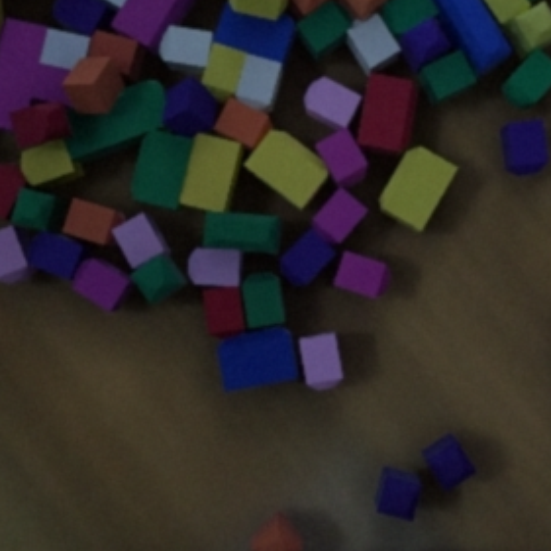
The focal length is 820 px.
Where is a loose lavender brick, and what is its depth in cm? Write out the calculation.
Pixel: (4, 261)
Edges: (0, 229), (20, 282)
Span in the image = √((20 - 0)² + (282 - 229)²) = 57 px
Real span ≈ 1.2 cm
Depth = focal length · real span / span in the image = 820 · 1.2 / 57 = 17.3 cm
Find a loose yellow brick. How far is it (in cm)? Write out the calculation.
Pixel: (42, 159)
Edges: (23, 173), (70, 157)
Span in the image = √((70 - 23)² + (173 - 157)²) = 50 px
Real span ≈ 1.1 cm
Depth = focal length · real span / span in the image = 820 · 1.1 / 50 = 18.0 cm
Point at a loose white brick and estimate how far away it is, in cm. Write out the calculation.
Pixel: (259, 73)
Edges: (252, 107), (266, 58)
Span in the image = √((266 - 252)² + (107 - 58)²) = 51 px
Real span ≈ 1.1 cm
Depth = focal length · real span / span in the image = 820 · 1.1 / 51 = 17.7 cm
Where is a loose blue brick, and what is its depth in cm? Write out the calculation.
Pixel: (275, 363)
Edges: (220, 364), (293, 351)
Span in the image = √((293 - 220)² + (364 - 351)²) = 74 px
Real span ≈ 1.6 cm
Depth = focal length · real span / span in the image = 820 · 1.6 / 74 = 17.7 cm
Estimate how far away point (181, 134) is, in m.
0.18
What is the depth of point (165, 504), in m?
0.19
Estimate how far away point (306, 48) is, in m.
0.19
